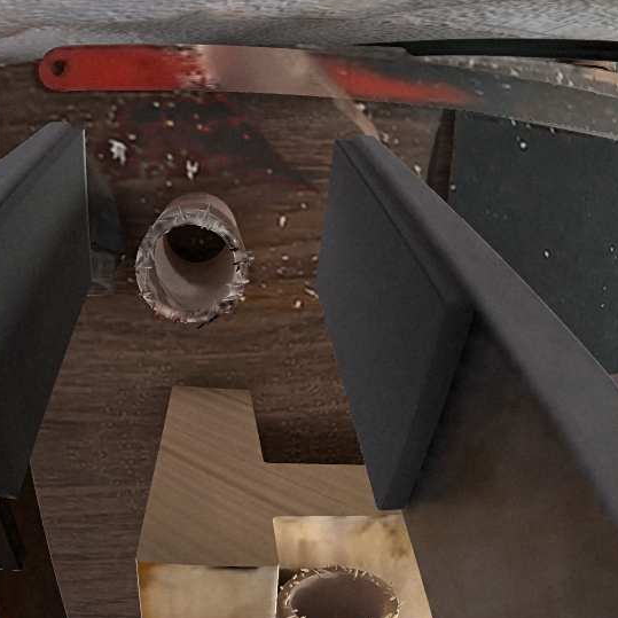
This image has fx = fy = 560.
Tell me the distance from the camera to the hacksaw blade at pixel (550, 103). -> Approx. 0.147 m
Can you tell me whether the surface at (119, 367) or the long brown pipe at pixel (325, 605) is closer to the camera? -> The long brown pipe at pixel (325, 605)
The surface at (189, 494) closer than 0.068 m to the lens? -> No
